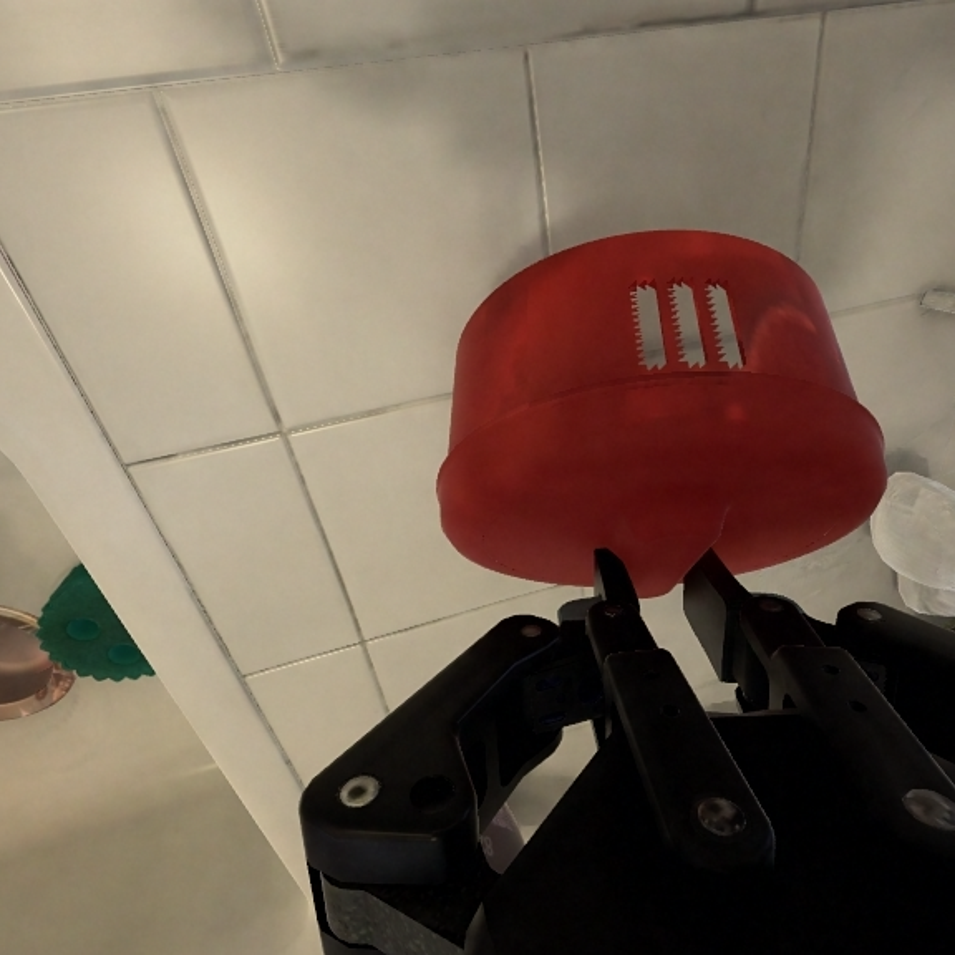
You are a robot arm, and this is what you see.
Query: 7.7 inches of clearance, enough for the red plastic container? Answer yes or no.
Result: Yes.
